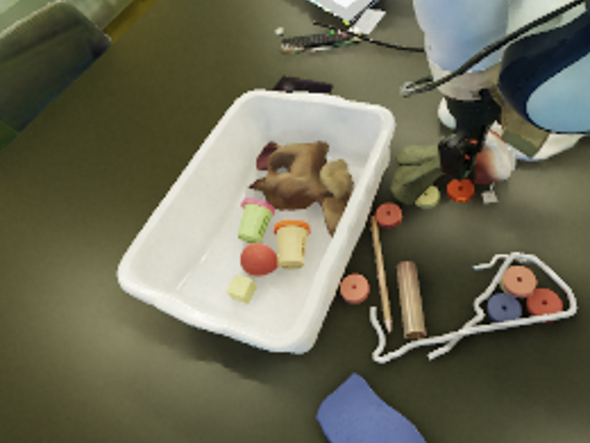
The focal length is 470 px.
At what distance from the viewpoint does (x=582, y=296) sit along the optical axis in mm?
544

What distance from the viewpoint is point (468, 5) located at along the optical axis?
34.6 centimetres

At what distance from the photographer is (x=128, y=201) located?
2.732ft

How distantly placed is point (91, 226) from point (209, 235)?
0.24 metres

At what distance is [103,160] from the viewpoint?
913 millimetres

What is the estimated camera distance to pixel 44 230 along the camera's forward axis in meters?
0.85

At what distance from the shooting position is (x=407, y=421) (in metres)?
0.52

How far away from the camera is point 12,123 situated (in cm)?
106.2

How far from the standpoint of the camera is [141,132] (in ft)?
3.05

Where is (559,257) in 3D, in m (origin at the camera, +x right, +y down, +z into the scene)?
(0.330, 0.035, 0.574)

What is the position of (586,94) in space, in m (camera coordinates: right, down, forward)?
(0.194, -0.088, 0.289)

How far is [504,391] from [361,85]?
0.55 m

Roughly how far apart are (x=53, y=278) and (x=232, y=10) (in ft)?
2.39

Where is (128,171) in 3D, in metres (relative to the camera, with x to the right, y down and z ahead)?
(-0.299, -0.108, 0.875)

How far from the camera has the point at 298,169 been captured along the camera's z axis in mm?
691
